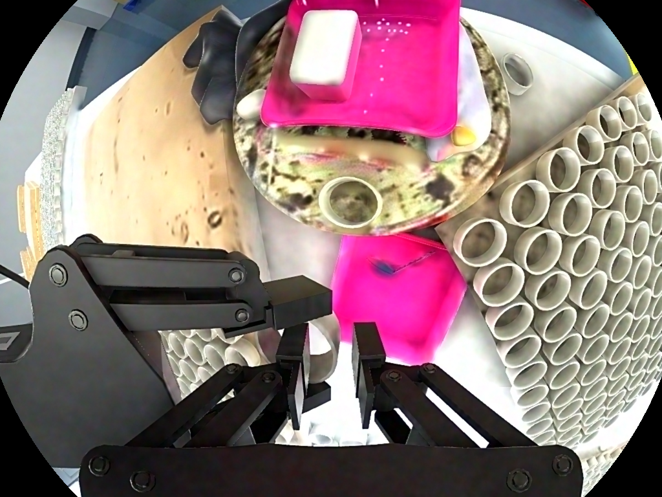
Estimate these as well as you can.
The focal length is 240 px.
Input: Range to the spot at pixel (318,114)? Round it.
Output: I'd say 14 centimeters.
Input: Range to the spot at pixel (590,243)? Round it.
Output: I'd say 11 centimeters.
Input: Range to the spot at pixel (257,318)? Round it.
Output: I'd say 6 centimeters.
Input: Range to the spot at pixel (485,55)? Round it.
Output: I'd say 10 centimeters.
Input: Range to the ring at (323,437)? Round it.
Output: I'd say 26 centimeters.
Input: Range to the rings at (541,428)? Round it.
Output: I'd say 14 centimeters.
